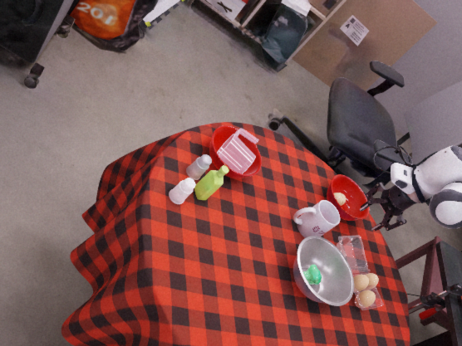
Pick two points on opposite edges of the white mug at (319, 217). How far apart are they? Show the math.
True size ≈ 12.3 cm
Edges: (298, 228), (337, 210)
Size in the image = sqrt((337 - 298)^2 + (228 - 210)^2) = 43 px
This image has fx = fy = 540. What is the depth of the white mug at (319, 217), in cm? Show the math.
Depth = focal length * true size / size in the image = 540 * 12.3 / 43 = 154.5 cm
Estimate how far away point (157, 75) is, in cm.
266.5
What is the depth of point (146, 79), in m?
2.600
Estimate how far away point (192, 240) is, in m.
1.283
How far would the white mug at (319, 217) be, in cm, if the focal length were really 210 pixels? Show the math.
Depth = focal length * true size / size in the image = 210 * 12.3 / 43 = 60.1 cm
